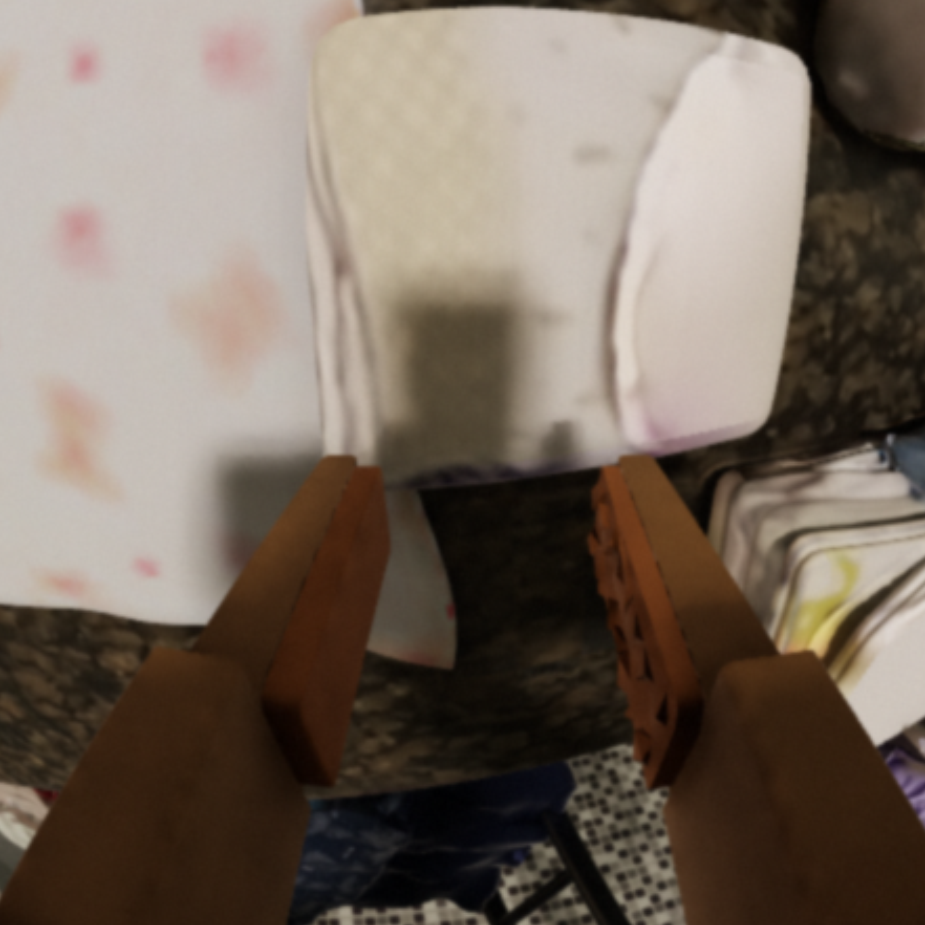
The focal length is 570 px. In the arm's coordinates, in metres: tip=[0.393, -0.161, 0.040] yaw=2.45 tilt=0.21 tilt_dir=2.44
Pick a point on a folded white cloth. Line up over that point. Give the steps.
Folded white cloth: pixel (485, 307)
Going straight down, the gripper lands at: (441, 379)
Error right in the picture ≈ 0.008 m
Error up in the picture ≈ 0.014 m
Picture right, in the arm's axes = (cos(yaw), sin(yaw)) = (cos(2.45), sin(2.45)) = (-0.770, 0.638)
Picture up, in the arm's axes = (-sin(yaw), cos(yaw)) = (-0.638, -0.770)
Move = error right × picture right + error up × picture up = 0.008 × (-0.770, 0.638) + 0.014 × (-0.638, -0.770) = (-0.015, -0.006) m
Target = tip + move = (0.393, -0.161) + (-0.015, -0.006) = (0.378, -0.167) m
Length of the move = √((-0.015)² + (-0.006)²) = 0.016 m
Lined up to begin with (within 0.02 m)? 0.016 < 0.02, so yes
